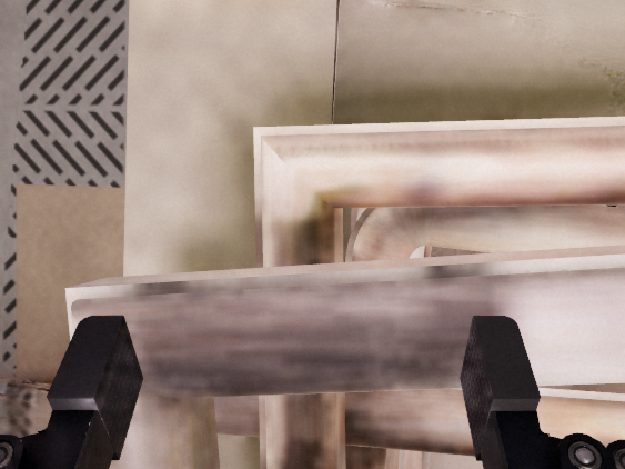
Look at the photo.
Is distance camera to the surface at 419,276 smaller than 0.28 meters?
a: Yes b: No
a
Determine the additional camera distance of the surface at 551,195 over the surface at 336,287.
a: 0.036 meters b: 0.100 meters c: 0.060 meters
c
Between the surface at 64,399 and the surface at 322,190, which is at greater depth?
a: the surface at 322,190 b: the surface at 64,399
a
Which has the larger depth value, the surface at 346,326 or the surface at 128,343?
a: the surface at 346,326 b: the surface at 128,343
a
